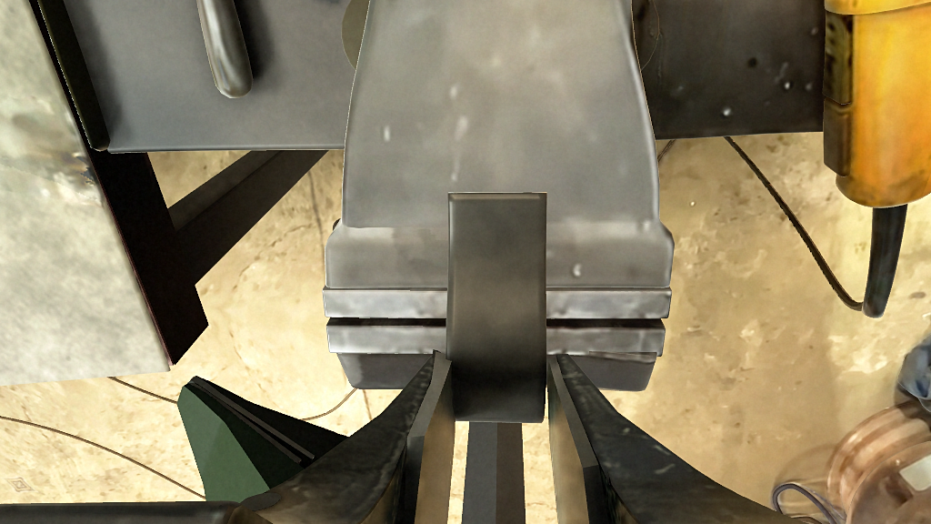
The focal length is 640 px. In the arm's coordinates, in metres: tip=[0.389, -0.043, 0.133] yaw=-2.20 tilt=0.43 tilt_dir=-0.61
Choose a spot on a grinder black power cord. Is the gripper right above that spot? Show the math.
Grinder black power cord: pixel (814, 252)
Going straight down, the gripper lands at: (499, 220)
Error right in the picture ~ 0.243 m
Error up in the picture ~ -0.126 m
Picture right, in the arm's axes = (cos(yaw), sin(yaw)) = (cos(-2.20), sin(-2.20)) = (-0.589, -0.808)
Picture up, in the arm's axes = (-sin(yaw), cos(yaw)) = (0.808, -0.589)
Move = error right * picture right + error up * picture up = 0.243 * (-0.589, -0.808) + (-0.126) * (0.808, -0.589) = (-0.245, -0.122) m
New position = tip + move = (0.389, -0.043) + (-0.245, -0.122) = (0.144, -0.165) m
Length of the move = sqrt((-0.245)**2 + (-0.122)**2) = 0.274 m
Lined up (within 0.02 m)? 0.274 >= 0.02, so no
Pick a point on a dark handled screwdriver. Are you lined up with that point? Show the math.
Dark handled screwdriver: pixel (221, 15)
Going straight down, the gripper lands at: (499, 220)
Error right in the picture ~ -0.149 m
Error up in the picture ~ 0.061 m
Picture right, in the arm's axes = (cos(yaw), sin(yaw)) = (cos(-2.20), sin(-2.20)) = (-0.589, -0.808)
Picture up, in the arm's axes = (-sin(yaw), cos(yaw)) = (0.808, -0.589)
Move = error right * picture right + error up * picture up = -0.149 * (-0.589, -0.808) + 0.061 * (0.808, -0.589) = (0.137, 0.084) m
New position = tip + move = (0.389, -0.043) + (0.137, 0.084) = (0.526, 0.041) m
Length of the move = sqrt(0.137**2 + 0.084**2) = 0.161 m
Lined up (within 0.02 m)? 0.161 >= 0.02, so no
